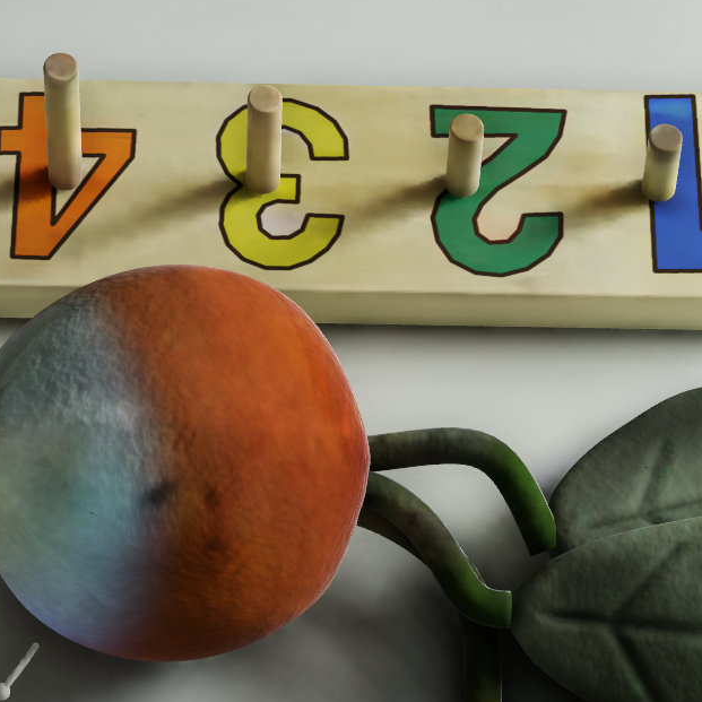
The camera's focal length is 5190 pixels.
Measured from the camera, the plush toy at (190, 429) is 0.964 m away.
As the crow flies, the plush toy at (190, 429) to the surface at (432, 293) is 0.101 m.
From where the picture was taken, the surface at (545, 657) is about 1.004 m away.
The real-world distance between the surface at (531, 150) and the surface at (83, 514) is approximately 0.152 m.
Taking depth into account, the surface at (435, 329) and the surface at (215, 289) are 0.088 m apart.
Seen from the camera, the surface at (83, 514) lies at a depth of 0.967 m.
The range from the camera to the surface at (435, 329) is 1.061 m.
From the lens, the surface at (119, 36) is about 1.097 m away.
